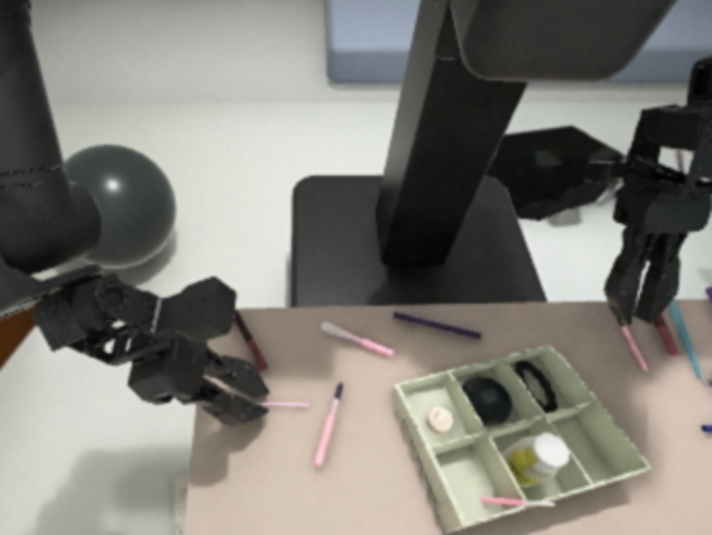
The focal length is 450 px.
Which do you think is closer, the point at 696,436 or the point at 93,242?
the point at 93,242

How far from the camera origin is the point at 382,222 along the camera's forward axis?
1.076 meters

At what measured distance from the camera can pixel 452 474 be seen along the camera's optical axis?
0.565 meters

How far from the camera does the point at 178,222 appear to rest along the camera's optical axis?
4.921 feet

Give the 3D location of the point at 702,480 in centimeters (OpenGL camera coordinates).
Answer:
(40.0, -25.4, -61.0)

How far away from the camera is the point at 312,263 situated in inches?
42.01

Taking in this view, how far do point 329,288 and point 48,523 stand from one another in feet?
2.831

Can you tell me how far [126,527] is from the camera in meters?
0.961

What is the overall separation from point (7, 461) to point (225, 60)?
6.126ft

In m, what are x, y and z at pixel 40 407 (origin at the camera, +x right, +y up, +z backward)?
(-0.860, -0.380, -1.079)

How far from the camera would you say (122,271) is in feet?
4.447

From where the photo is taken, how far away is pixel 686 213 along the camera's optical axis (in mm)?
629

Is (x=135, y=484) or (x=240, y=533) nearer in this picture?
(x=240, y=533)

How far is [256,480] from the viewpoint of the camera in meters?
0.529

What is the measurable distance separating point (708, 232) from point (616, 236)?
311mm

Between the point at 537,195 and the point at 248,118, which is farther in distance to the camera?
the point at 248,118

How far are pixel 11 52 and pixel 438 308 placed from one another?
1.958ft
